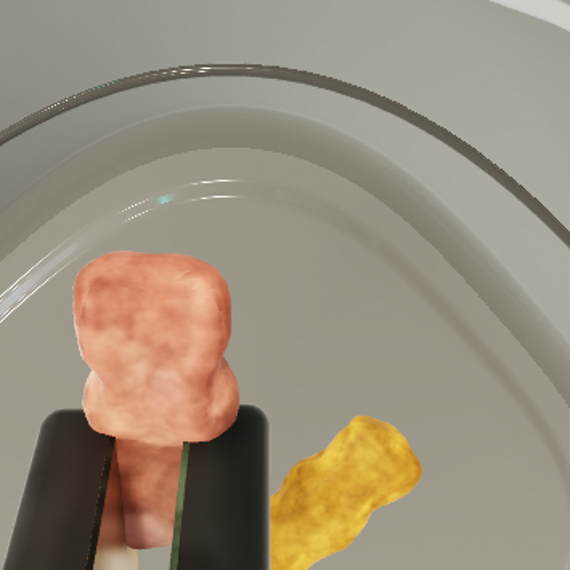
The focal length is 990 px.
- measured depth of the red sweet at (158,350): 73 millimetres
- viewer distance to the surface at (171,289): 71 millimetres
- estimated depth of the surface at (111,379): 74 millimetres
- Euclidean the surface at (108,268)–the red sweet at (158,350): 7 millimetres
